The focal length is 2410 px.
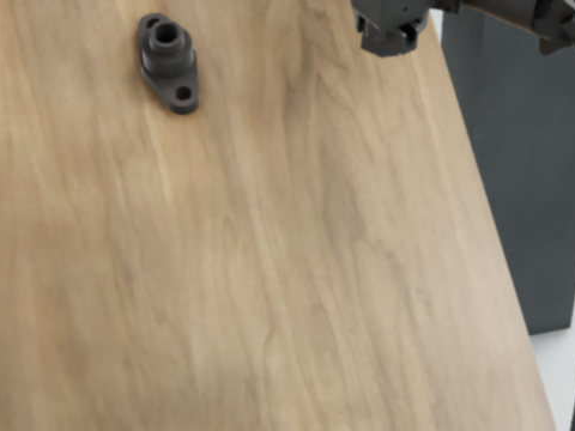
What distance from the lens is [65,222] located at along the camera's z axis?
204.6cm

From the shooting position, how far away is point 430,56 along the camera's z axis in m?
2.135

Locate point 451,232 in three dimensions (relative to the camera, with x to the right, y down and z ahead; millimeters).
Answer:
(138, 15, 2034)

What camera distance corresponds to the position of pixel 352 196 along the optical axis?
2055 mm

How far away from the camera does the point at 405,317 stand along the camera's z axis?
78.33 inches

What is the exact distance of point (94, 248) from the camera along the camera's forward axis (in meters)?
2.031

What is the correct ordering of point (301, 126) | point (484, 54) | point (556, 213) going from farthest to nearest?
point (556, 213) → point (484, 54) → point (301, 126)

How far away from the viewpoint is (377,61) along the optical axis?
2.133 m

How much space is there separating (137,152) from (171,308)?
16.1 centimetres

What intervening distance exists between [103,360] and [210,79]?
0.296m

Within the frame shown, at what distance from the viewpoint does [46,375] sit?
6.448 feet

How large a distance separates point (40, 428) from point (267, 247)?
0.819 ft

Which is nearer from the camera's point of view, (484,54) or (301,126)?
(301,126)

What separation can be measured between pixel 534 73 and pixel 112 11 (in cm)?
46.2

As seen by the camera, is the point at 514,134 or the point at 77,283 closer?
the point at 77,283

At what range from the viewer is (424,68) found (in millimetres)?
2128

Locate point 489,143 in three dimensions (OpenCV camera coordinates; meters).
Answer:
(0.208, -0.075, 2.476)

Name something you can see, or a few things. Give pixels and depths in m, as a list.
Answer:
- black holder [167, 64]: 2.091 m
